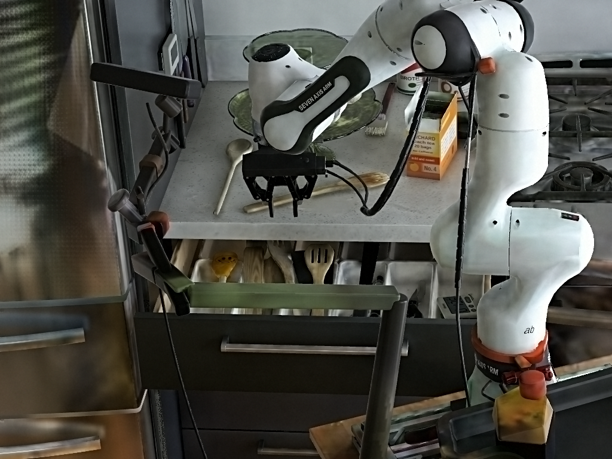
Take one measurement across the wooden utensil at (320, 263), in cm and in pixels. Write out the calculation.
Real size: about 5.0 cm
Edge pixels: (306, 263), (331, 263)
Apparent size = 331 - 306 = 25 px
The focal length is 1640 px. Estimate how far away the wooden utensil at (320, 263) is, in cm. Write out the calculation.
Distance = focal length * real size / apparent size = 1640 * 5.0 / 25 = 328.0 cm
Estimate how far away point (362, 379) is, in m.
2.957
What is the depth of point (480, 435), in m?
2.522
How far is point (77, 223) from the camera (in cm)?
290.3
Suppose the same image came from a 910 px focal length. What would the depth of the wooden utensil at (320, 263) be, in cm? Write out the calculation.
Distance = focal length * real size / apparent size = 910 * 5.0 / 25 = 182.0 cm
